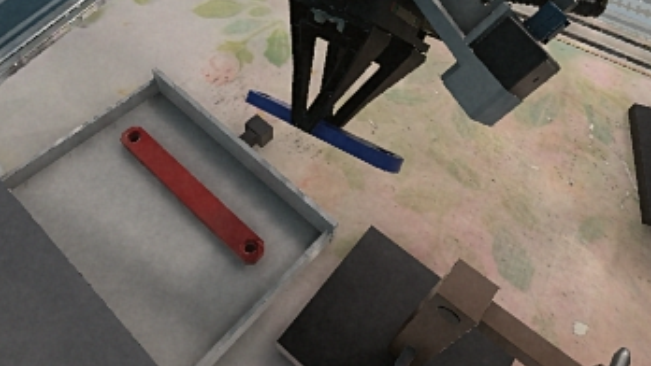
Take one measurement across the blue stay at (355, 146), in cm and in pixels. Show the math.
Physical span ≈ 5.8 cm
Opposite edges: (314, 127), (400, 167)
Span in pixels = √((400 − 314)² + (167 − 127)²) = 95 px
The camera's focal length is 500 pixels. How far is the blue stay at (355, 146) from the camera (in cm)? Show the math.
Distance from the camera = focal length × physical span / span in pixels = 500 × 5.8 / 95 = 30.5 cm
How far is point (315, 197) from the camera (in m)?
0.413
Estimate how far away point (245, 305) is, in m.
0.347
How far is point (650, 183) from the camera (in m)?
0.431
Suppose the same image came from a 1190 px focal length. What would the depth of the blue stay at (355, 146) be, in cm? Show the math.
Distance from the camera = focal length × physical span / span in pixels = 1190 × 5.8 / 95 = 72.7 cm
